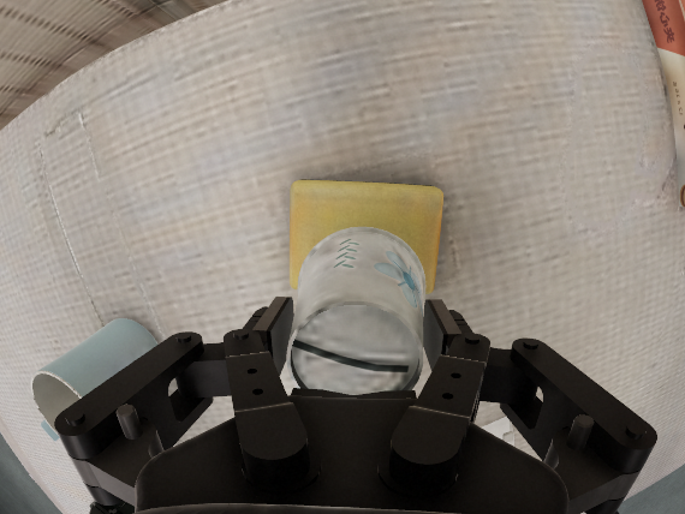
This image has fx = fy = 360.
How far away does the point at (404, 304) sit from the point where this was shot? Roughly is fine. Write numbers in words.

five inches

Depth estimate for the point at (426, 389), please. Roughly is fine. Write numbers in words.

three inches

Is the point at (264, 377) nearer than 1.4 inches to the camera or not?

no

